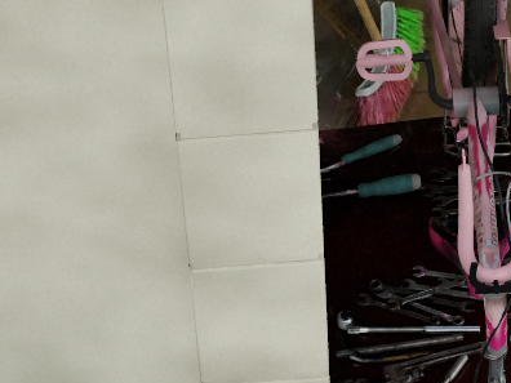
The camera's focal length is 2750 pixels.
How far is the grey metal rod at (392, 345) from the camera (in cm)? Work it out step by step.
Physical size ≈ 20.0 cm
Edges: (335, 354), (463, 336)
Apparent size = √((463 - 335)² + (354 - 336)²) = 129 px
Depth = focal length × physical size / apparent size = 2750 × 20.0 / 129 = 426.4 cm
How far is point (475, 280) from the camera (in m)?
3.844
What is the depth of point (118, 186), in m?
2.823
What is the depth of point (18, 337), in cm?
298.2
